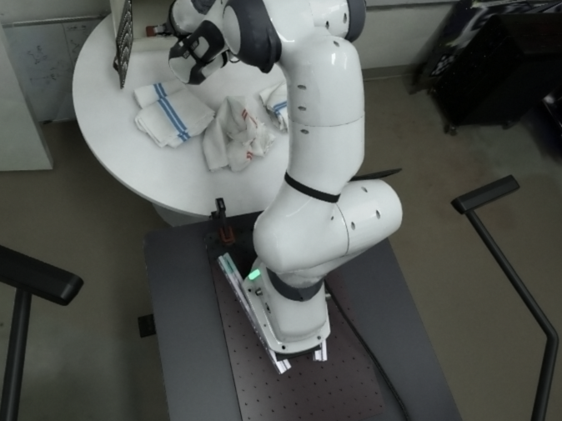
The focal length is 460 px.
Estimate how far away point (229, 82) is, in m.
1.470
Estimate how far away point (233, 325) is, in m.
1.002
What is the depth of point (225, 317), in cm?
100.7
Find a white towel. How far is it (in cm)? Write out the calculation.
Position in the image: (230, 127)
Edge pixels: (205, 155), (256, 117)
Size in pixels = sqrt((256 - 205)**2 + (155 - 117)**2) = 64 px
Actual size ~ 19.3 cm
Depth = focal length * actual size / size in pixels = 460 * 19.3 / 64 = 138.7 cm
